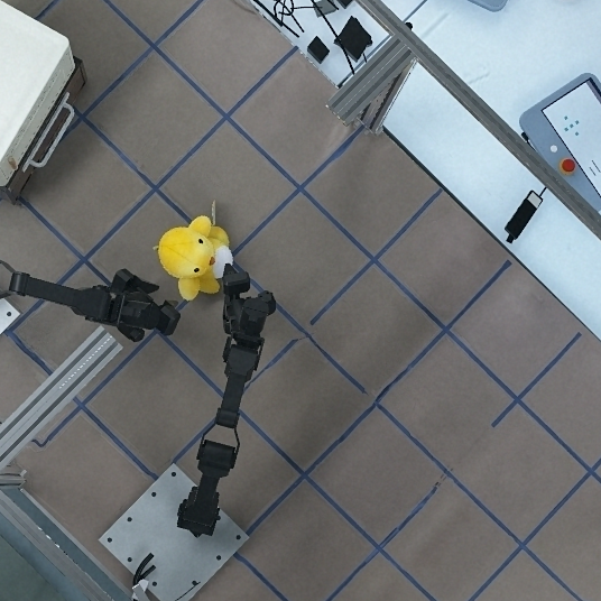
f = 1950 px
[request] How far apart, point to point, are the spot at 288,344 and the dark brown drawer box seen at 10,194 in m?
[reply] 0.73 meters
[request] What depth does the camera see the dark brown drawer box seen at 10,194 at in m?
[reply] 4.45 meters
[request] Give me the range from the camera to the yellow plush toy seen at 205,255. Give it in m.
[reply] 4.39 meters
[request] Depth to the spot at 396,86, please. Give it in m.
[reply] 4.11 meters
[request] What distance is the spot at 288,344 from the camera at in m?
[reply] 4.59 meters
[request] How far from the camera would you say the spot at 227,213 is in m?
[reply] 4.61 meters
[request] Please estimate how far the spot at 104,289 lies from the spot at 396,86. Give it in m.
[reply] 0.77 meters
